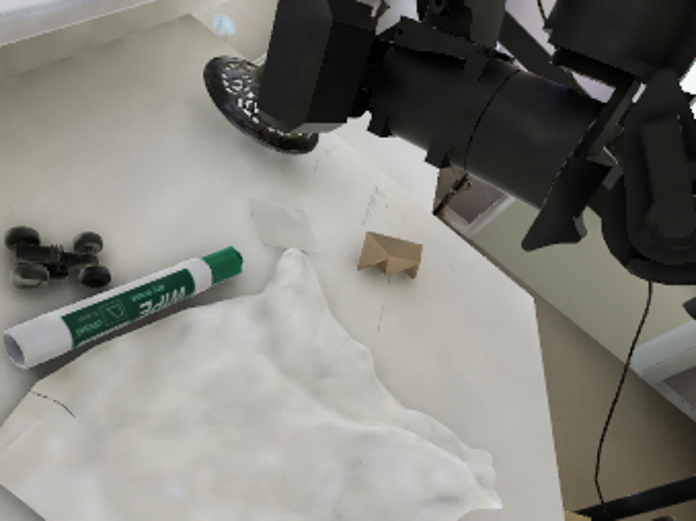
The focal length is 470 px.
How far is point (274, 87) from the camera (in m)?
0.216
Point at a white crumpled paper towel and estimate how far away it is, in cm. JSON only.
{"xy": [237, 431], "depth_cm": 20.6}
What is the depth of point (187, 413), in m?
0.201
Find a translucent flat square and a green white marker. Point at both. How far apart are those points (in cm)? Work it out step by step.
Translucent flat square: at (286, 220), depth ≈ 32.5 cm
Green white marker: at (44, 341), depth ≈ 17.4 cm
Difference in the image plane ≈ 10.1 cm
Depth difference = 32.5 - 17.4 = 15.1 cm
Total distance = √(difference in the image plane² + depth difference²) = √(10.1² + 15.1²) = 18.2 cm
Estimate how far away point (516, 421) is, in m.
0.361
